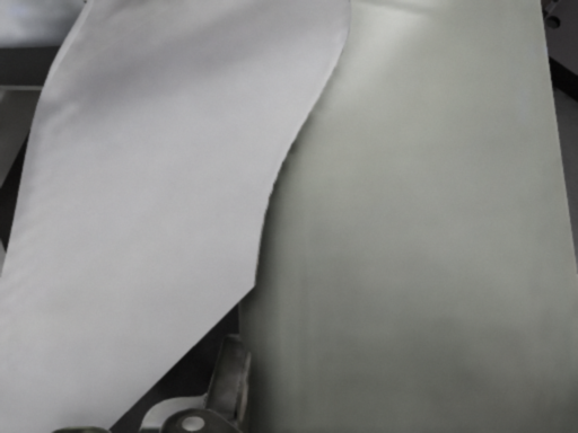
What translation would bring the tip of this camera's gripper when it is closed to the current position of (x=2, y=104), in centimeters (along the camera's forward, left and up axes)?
(1.4, 11.8, 6.9)

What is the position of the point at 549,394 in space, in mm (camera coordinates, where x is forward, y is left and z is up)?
(132, -56, -38)

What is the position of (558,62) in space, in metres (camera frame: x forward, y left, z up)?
(0.223, -0.098, 0.056)

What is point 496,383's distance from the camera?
0.435 feet

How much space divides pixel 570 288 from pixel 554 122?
4.3cm

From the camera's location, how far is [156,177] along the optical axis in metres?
0.135

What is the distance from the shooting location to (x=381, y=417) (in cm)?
13.1

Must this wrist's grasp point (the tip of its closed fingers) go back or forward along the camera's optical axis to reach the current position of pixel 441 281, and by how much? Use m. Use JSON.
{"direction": "back", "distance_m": 0.031}

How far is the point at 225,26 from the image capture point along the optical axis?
0.457ft

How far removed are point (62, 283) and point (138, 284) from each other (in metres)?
0.016

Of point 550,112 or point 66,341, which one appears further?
point 550,112

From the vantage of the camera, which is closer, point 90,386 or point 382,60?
point 90,386

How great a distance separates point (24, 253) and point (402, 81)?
9.5cm

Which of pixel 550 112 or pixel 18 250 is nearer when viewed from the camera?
pixel 18 250

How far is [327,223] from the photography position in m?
0.139

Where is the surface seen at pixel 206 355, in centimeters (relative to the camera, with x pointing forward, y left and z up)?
(21.1, 2.8, -4.8)

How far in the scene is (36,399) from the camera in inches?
5.05

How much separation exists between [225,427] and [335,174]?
0.061 metres

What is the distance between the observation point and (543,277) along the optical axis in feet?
0.455

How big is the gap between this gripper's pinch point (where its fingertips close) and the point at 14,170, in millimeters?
158

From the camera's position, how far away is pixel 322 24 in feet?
0.461

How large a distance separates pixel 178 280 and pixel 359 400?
0.047 meters

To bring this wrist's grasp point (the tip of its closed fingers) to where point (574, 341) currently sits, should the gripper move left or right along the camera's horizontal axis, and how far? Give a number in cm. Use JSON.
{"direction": "right", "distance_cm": 3.1}

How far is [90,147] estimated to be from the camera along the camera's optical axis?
13.5cm

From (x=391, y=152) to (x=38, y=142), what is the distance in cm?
7.9
